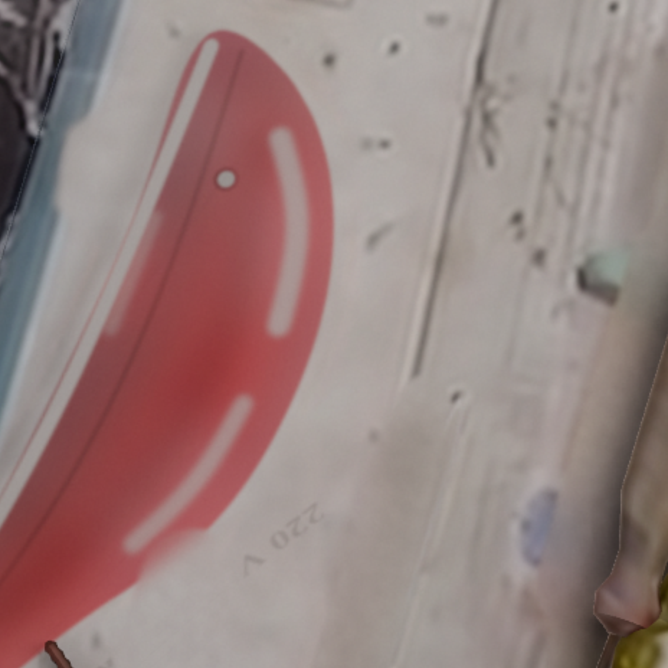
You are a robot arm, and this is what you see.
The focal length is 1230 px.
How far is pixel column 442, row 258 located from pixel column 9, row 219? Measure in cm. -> 9.1 cm
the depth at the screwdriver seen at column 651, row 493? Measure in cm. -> 23.4 cm
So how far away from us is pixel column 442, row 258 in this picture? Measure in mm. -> 258 mm
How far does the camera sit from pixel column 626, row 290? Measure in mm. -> 258 mm
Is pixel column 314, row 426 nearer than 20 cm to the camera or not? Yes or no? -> no
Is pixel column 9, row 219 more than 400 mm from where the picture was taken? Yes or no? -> no
